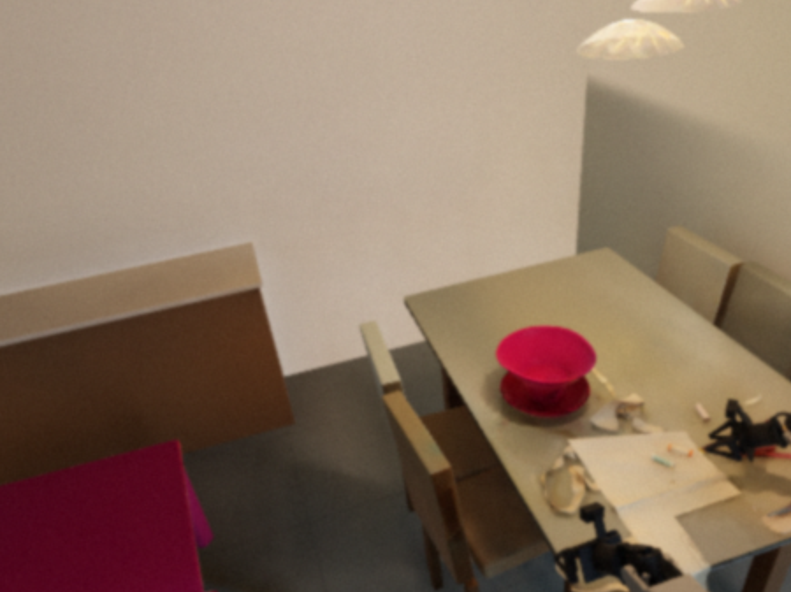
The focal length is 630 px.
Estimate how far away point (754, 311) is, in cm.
213.7
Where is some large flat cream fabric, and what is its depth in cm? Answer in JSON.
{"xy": [679, 489], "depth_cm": 154.1}
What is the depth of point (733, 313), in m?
2.23
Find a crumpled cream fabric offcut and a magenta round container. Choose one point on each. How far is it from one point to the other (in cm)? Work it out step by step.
Crumpled cream fabric offcut: at (610, 422), depth ≈ 173.7 cm
Magenta round container: at (535, 375), depth ≈ 186.4 cm
Offset in the image plane ≈ 22.1 cm
Depth offset = 186.4 - 173.7 = 12.7 cm
Distance = √(offset in the image plane² + depth offset²) = √(22.1² + 12.7²) = 25.5 cm
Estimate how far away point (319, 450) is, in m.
2.95
